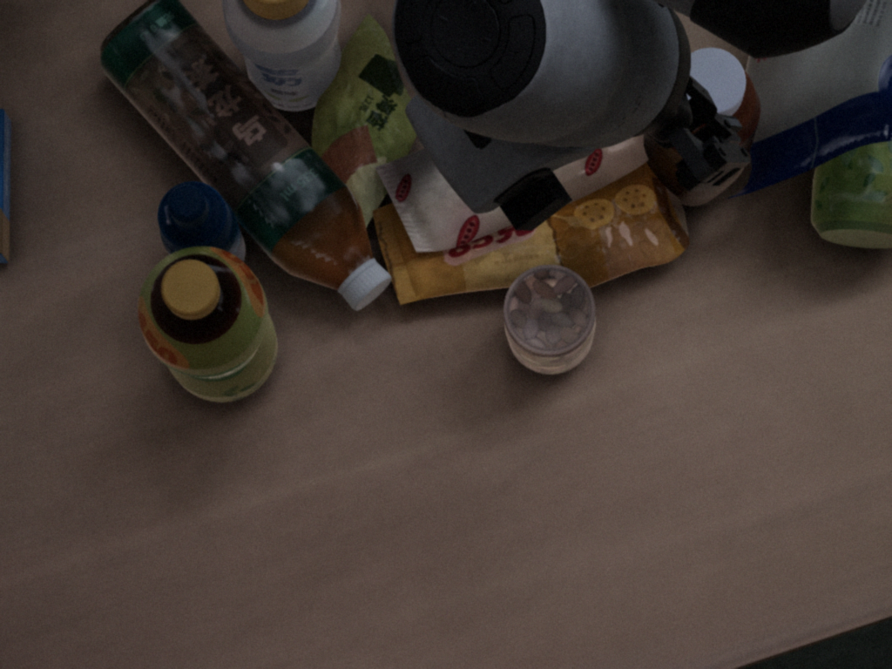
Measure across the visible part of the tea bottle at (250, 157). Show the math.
Real span ≈ 20.2 cm
Edge pixels: (125, 18), (353, 271)
Apparent span = sqrt((353 - 125)^2 + (271 - 18)^2) = 341 px
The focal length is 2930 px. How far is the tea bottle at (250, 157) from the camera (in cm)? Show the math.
Depth = focal length * real span / apparent span = 2930 * 20.2 / 341 = 173.6 cm
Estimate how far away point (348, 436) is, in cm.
173.8
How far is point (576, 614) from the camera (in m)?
1.715
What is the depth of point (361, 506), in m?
1.730
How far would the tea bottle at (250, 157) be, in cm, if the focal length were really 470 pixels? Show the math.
Depth = focal length * real span / apparent span = 470 * 20.2 / 341 = 27.8 cm
